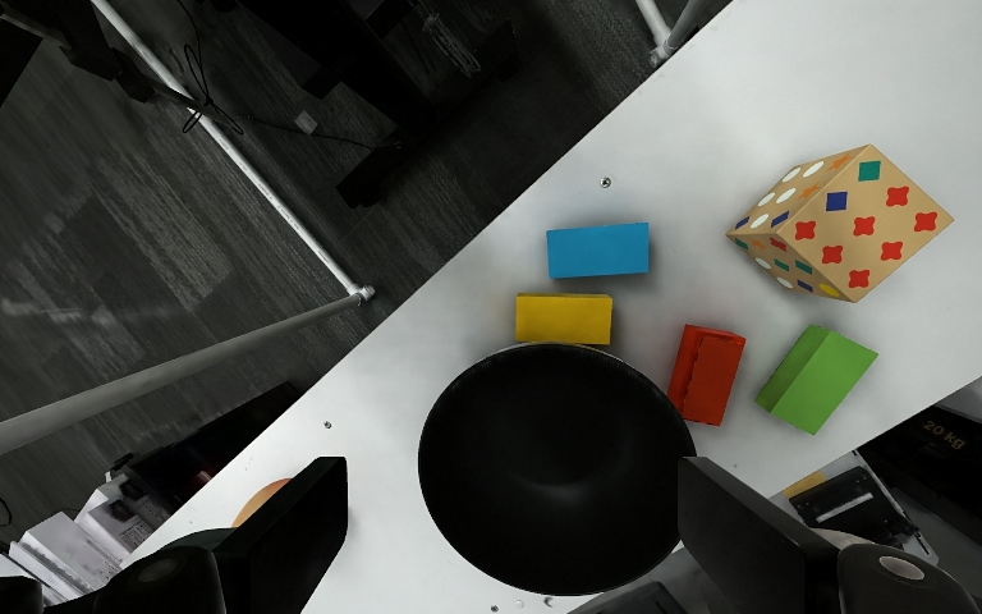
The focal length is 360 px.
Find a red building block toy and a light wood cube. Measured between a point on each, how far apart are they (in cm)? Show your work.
Red building block toy: pixel (697, 362), depth ~ 24.3 cm
Light wood cube: pixel (843, 227), depth ~ 18.8 cm
Gap across the image ~ 9.0 cm
Depth gap = 24.3 - 18.8 = 5.5 cm
Straight-line distance = sqrt(gap across the image**2 + depth gap**2) = sqrt(9.0**2 + 5.5**2) = 10.5 cm
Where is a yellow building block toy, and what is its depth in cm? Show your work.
Position in the image: (556, 317)
Opposite edges: (516, 316), (610, 319)
Span in pixels = sqrt((610 - 516)**2 + (319 - 316)**2) = 94 px
Physical span ~ 6.4 cm
Depth = focal length * physical span / span in pixels = 360 * 6.4 / 94 = 24.5 cm
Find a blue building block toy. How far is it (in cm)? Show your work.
Position in the image: (624, 242)
Opposite edges: (547, 253), (647, 247)
Span in pixels = sqrt((647 - 547)**2 + (253 - 247)**2) = 100 px
Physical span ~ 6.4 cm
Depth = focal length * physical span / span in pixels = 360 * 6.4 / 100 = 23.0 cm
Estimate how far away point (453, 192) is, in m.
1.098
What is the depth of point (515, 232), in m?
0.268
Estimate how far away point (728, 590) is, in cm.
7.4
